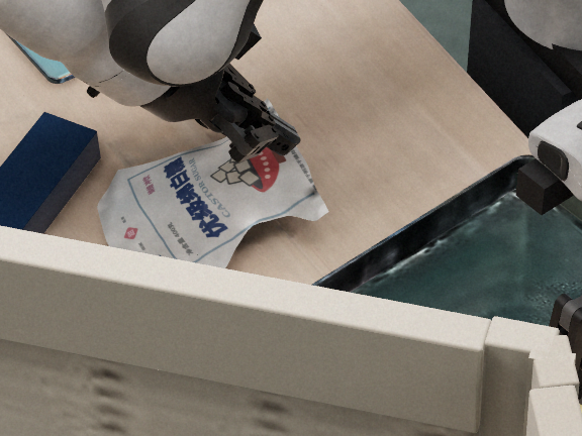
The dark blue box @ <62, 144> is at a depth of eight feet.
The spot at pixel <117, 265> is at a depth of four feet.
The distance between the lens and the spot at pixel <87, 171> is eight feet.
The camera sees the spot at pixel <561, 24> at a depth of nine feet.
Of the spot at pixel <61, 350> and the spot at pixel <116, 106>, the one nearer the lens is the spot at pixel <61, 350>.
